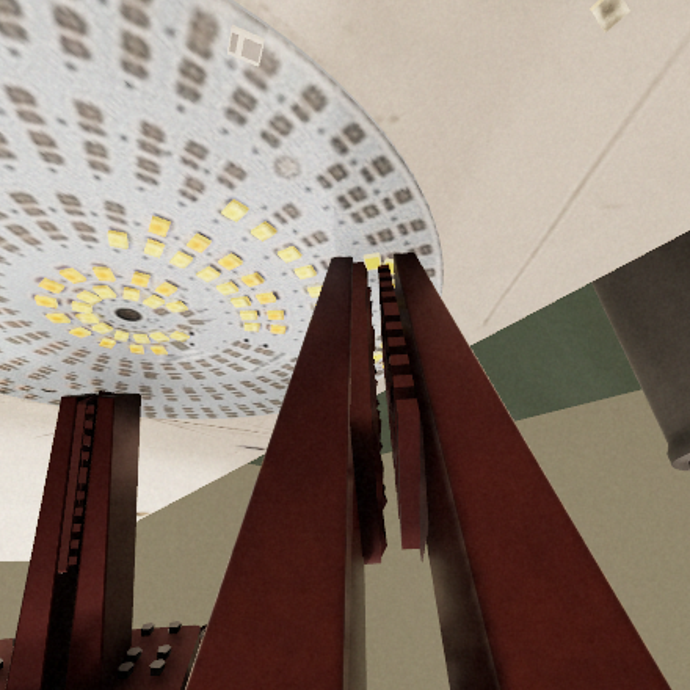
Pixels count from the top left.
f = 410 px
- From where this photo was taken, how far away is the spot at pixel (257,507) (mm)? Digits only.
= 30
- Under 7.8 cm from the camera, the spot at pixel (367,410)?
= yes
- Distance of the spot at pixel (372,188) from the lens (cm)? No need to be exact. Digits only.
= 6
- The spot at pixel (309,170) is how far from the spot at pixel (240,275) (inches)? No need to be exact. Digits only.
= 1
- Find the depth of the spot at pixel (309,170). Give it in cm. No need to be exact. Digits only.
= 6
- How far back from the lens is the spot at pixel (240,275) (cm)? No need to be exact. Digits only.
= 8
